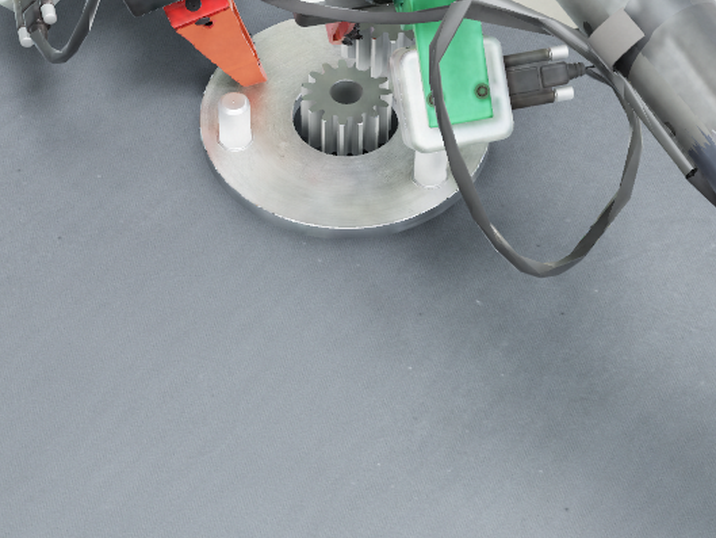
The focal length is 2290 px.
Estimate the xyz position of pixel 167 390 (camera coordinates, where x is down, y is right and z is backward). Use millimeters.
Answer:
(52, -82, -987)

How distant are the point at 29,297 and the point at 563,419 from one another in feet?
0.796

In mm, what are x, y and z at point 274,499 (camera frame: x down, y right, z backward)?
(96, -35, -954)

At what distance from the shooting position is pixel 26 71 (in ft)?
3.621

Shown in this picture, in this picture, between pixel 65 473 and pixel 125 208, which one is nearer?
pixel 65 473

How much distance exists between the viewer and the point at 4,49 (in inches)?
43.80

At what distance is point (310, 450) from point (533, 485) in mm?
95

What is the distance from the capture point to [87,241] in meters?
1.038

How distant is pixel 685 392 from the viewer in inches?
39.00

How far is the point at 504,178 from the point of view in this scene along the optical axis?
1065 millimetres

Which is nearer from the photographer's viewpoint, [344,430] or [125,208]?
[344,430]

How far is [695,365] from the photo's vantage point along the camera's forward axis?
1.000 meters

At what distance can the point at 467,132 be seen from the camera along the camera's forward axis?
3.017ft

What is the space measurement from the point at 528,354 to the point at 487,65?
0.147 metres

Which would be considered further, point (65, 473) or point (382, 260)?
point (382, 260)

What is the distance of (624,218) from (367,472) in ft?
0.600

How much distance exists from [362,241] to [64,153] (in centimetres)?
14.8

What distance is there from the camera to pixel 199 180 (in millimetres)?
1062

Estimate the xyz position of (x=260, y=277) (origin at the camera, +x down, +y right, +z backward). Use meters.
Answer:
(0.004, -0.044, -1.027)

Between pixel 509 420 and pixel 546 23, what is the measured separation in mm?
275

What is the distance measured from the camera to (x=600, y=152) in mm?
1076
